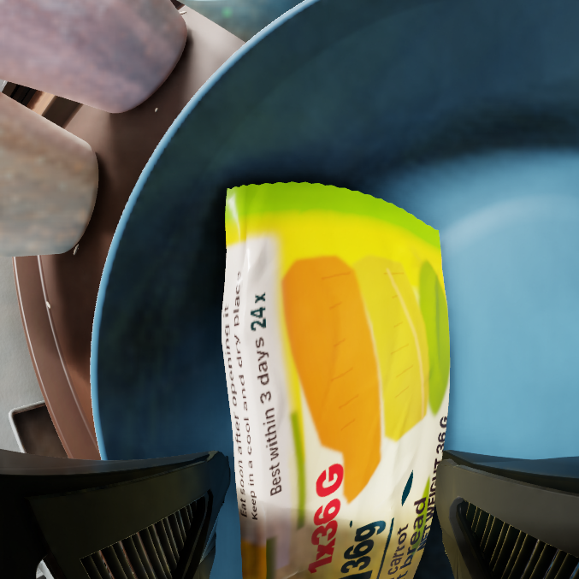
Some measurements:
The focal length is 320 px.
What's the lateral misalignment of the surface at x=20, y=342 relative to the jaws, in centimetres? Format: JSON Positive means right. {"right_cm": -18.8}
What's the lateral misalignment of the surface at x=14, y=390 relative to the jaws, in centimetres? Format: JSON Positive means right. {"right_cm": -17.7}
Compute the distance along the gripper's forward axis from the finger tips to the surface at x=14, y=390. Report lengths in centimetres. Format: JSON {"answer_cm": 4.7}
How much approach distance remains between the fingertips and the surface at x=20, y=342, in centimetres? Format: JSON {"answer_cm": 6.3}
